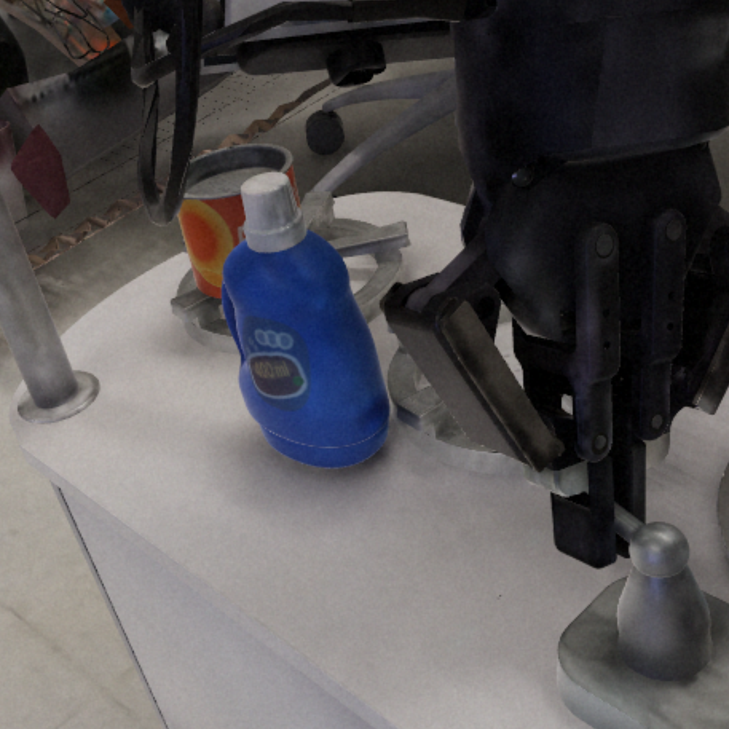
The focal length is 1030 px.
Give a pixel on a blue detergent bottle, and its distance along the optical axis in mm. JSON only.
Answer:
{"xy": [311, 303], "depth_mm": 407}

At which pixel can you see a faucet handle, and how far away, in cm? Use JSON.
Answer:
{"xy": [648, 643], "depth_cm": 31.5}

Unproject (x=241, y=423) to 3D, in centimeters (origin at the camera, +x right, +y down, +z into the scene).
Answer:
(-6.0, 2.9, 49.6)

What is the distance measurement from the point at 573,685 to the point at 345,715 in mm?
106

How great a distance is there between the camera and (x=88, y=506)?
47.7cm

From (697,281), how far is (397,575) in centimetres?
15.4

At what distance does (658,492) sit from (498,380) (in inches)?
6.40

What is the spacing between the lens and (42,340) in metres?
0.508

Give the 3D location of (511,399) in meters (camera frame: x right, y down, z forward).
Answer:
(0.040, 0.010, 0.283)

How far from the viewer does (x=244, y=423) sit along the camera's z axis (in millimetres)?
496

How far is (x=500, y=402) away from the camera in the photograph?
281 mm

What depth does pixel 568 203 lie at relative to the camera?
0.936 feet

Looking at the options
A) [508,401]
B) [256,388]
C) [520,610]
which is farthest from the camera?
[256,388]

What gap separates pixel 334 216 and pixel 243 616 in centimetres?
30.6

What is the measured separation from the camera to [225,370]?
53.7 centimetres

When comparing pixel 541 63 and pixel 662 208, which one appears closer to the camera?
pixel 541 63

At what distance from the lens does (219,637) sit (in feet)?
1.514

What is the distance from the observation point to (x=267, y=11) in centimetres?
25.2

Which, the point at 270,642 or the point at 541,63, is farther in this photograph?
the point at 270,642
